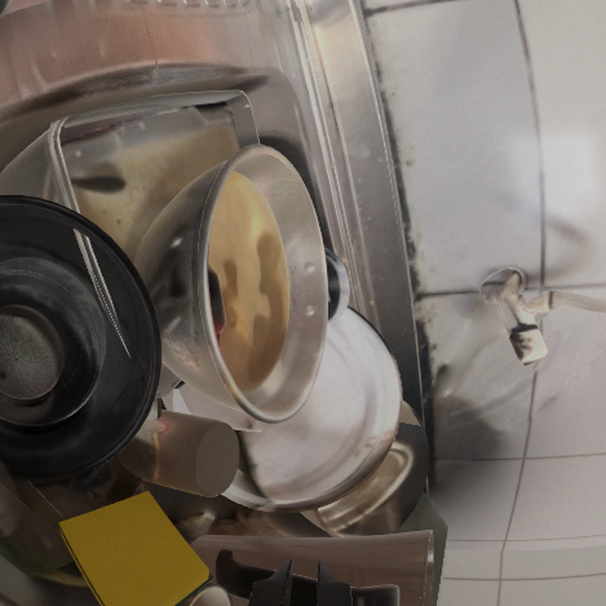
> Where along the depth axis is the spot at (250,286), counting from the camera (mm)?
~251 mm
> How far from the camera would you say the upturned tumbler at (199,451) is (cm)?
~24.9 cm
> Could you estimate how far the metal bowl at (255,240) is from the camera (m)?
~0.262 m
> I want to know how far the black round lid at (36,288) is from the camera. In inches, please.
~6.1 in
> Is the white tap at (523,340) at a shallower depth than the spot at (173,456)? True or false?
false
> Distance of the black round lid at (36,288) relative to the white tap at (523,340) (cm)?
~43.7 cm
